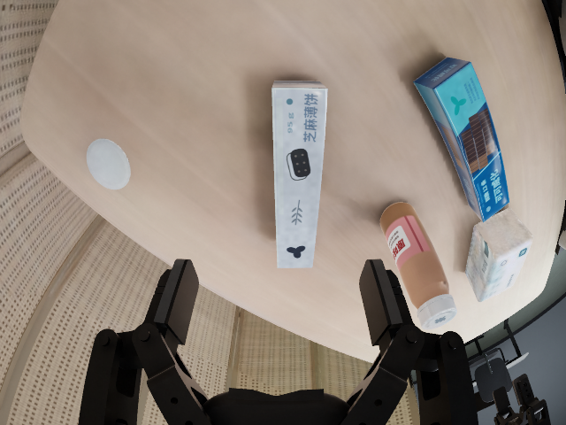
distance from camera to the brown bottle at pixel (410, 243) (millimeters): 243
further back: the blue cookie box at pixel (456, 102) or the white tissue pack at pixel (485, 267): white tissue pack
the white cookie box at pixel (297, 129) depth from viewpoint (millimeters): 196
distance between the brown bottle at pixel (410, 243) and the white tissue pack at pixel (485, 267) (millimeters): 206
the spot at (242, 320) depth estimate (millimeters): 1410
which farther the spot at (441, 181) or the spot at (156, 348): spot at (441, 181)
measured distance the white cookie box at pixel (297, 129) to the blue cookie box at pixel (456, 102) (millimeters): 156
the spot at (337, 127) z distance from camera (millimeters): 242
